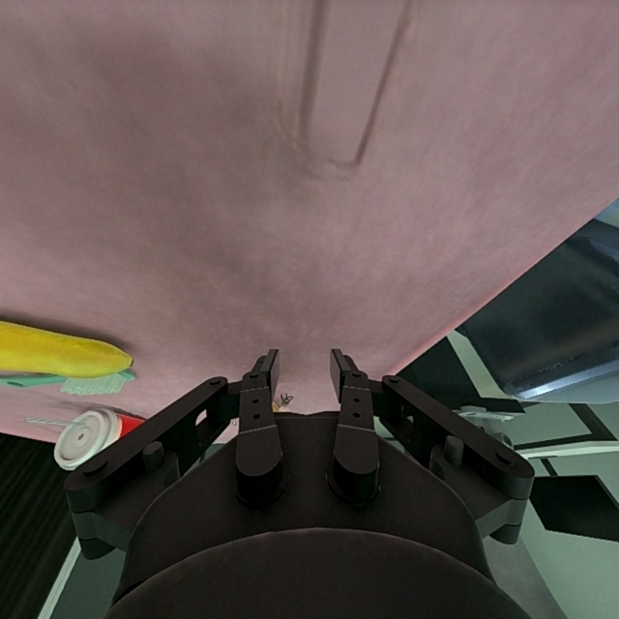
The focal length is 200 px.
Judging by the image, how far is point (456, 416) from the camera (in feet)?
0.26

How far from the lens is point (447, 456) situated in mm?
69

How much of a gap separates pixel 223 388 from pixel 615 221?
1.660 ft

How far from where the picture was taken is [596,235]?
258mm

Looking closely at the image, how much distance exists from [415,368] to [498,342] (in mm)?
140

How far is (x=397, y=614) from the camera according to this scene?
0.062 feet

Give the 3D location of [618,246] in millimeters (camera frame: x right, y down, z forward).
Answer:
(385, -79, 251)

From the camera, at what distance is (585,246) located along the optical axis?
0.26 metres

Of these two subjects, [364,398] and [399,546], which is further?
[364,398]

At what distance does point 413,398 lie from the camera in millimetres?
91

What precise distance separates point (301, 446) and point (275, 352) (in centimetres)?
8.1

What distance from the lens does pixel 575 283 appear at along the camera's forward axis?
250 millimetres

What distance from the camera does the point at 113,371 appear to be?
190 mm

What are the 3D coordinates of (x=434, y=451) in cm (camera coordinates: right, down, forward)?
(4.5, 5.1, 7.3)

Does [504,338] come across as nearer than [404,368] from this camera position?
Yes

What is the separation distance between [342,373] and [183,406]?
80 millimetres

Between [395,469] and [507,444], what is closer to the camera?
[395,469]
